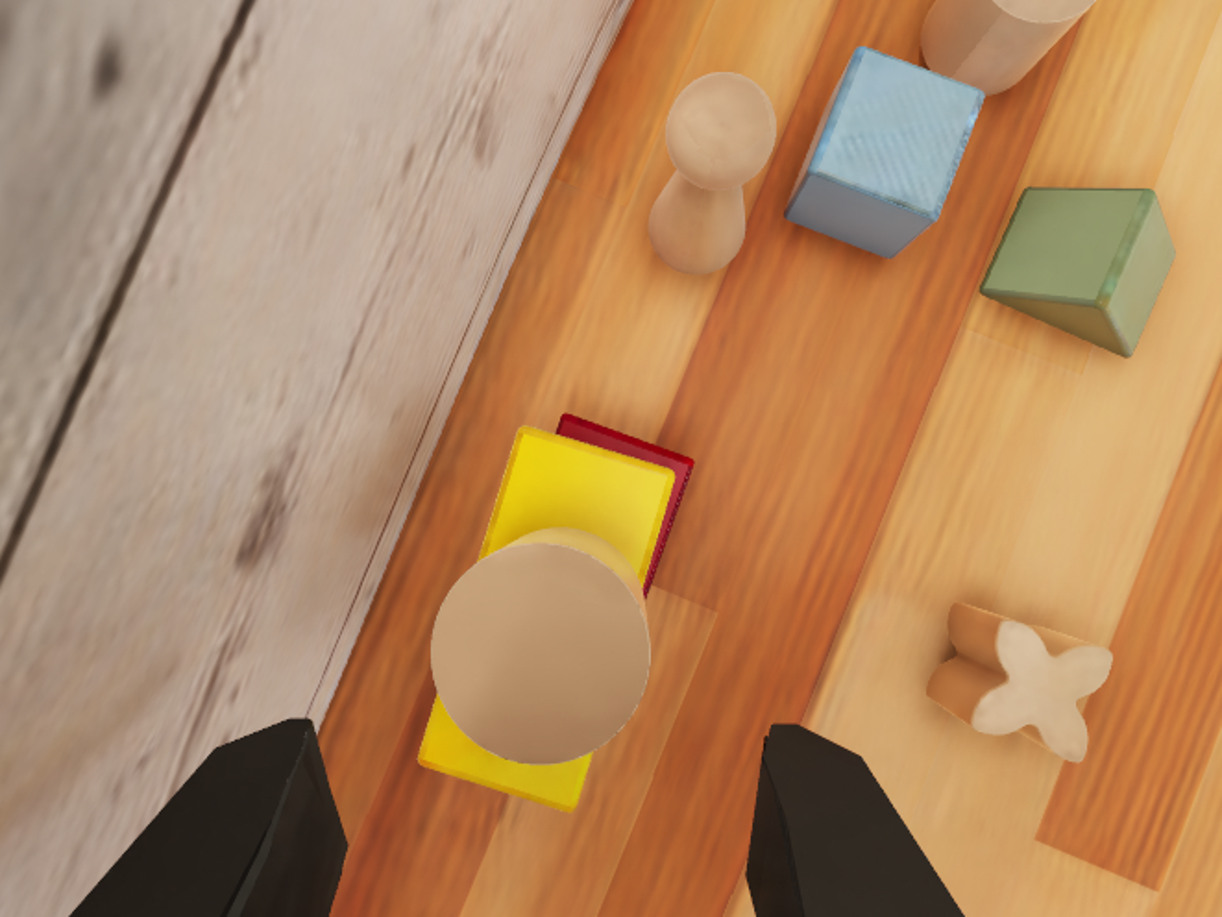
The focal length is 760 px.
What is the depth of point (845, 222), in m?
0.177
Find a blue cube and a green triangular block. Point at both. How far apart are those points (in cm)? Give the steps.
Blue cube: at (895, 106), depth ≈ 16.1 cm
Green triangular block: at (1119, 268), depth ≈ 16.8 cm
Gap in the image plane ≈ 6.2 cm
Depth gap = 16.8 - 16.1 = 0.7 cm
Distance = √(gap in the image plane² + depth gap²) = √(6.2² + 0.7²) = 6.2 cm
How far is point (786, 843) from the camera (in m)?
0.076
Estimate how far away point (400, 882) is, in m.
0.184
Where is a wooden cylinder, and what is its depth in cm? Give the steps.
Location: (511, 675)
Edge pixels: (442, 701), (644, 600)
Span in pixels = √((644 - 442)² + (701 - 600)²) = 226 px
True span ≈ 2.9 cm
Depth = focal length × true span / span in pixels = 760 × 2.9 / 226 = 9.8 cm
